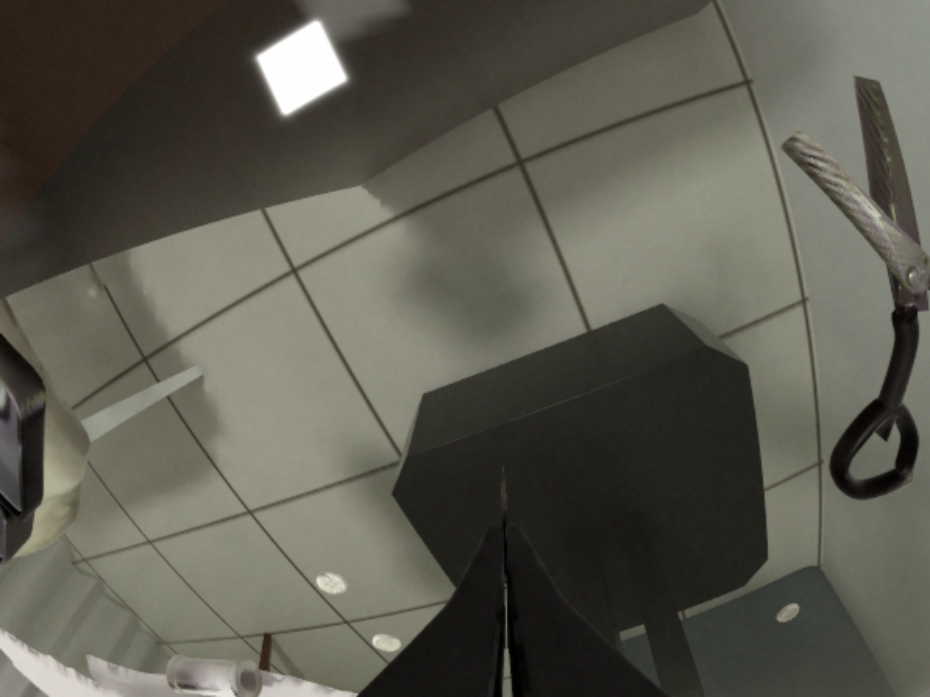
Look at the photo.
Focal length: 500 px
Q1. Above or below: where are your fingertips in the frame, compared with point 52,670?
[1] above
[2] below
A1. 1

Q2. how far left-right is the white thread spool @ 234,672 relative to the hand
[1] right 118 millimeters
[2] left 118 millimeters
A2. 2

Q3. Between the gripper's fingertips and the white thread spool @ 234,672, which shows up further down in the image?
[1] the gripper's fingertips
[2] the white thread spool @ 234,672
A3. 2

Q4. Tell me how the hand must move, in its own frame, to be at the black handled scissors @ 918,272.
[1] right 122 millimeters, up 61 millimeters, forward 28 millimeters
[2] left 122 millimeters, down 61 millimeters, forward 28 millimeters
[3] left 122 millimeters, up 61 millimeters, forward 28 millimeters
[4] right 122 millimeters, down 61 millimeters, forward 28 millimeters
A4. 1

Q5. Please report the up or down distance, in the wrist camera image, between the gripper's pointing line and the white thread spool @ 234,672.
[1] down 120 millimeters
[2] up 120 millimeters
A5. 1

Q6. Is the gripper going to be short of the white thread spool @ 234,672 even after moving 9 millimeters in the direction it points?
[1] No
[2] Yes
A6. 2

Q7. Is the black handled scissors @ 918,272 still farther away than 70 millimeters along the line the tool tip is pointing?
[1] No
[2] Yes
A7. 1

